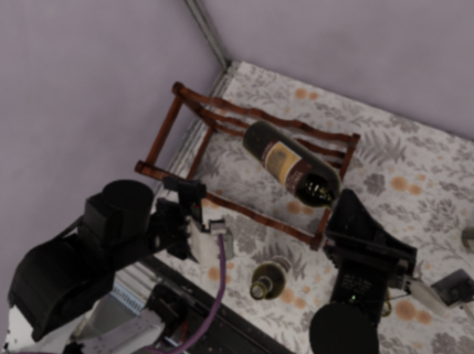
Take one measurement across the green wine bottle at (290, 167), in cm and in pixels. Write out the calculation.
Actual size: about 7.2 cm
Endpoints: (279, 184), (305, 149)
Apparent size = sqrt((305 - 279)^2 + (184 - 149)^2) = 44 px
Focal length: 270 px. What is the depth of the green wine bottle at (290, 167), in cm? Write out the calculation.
Depth = focal length * actual size / apparent size = 270 * 7.2 / 44 = 44.2 cm
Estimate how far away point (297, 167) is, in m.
0.41
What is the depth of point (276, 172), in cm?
44.6
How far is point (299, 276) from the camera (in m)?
0.73
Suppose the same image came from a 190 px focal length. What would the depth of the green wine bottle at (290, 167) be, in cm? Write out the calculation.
Depth = focal length * actual size / apparent size = 190 * 7.2 / 44 = 31.1 cm
